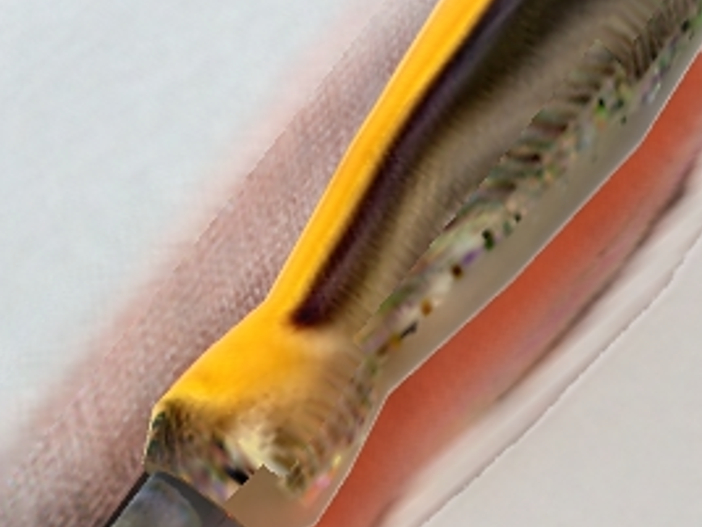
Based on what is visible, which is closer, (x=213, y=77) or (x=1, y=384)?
(x=1, y=384)

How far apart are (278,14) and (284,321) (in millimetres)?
48

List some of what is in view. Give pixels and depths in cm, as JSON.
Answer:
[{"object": "yellow black screwdriver", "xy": [360, 281], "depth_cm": 14.8}]

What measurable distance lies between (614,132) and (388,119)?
2.2cm

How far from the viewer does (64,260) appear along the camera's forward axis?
6.64 inches

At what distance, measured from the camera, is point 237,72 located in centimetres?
17.9

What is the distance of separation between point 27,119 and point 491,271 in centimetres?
6.6

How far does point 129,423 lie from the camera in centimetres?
16.7

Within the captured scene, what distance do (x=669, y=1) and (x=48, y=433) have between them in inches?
2.88

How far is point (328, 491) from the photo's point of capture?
14.6 centimetres

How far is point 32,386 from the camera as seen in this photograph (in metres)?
0.160

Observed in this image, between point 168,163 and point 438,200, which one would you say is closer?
point 438,200

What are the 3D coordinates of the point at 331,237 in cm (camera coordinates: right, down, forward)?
(-0.2, -0.2, 15.1)

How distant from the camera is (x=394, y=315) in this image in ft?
0.487

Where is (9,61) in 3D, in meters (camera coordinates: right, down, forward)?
(-0.041, -0.024, 0.202)

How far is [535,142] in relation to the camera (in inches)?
5.99

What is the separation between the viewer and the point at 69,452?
0.161m
